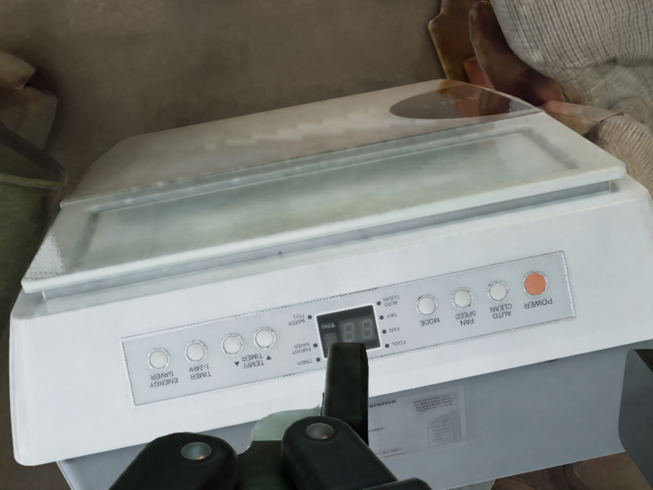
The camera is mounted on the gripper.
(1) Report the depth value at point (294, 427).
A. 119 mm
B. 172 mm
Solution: A.
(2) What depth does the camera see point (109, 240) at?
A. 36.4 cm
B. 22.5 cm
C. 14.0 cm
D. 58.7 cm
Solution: D.
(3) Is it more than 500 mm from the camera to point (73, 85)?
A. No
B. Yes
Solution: B.
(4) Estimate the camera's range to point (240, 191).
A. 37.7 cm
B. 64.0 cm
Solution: B.
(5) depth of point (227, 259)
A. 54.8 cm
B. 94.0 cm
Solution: A.
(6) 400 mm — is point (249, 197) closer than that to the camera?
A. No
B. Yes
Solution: A.
